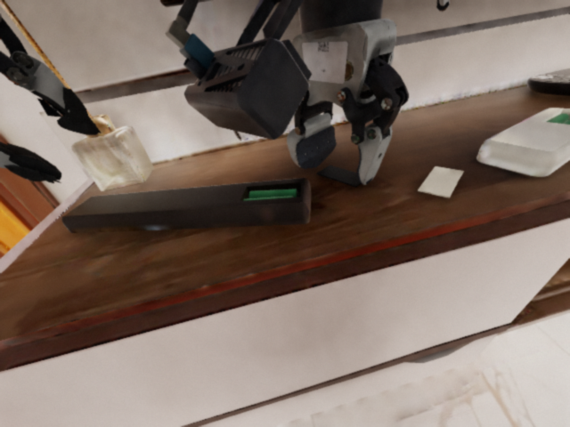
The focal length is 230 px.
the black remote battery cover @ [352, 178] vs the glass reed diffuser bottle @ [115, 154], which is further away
the glass reed diffuser bottle

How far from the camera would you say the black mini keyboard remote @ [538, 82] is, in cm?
35.0 cm

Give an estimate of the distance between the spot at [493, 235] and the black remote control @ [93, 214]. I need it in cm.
32.6 cm

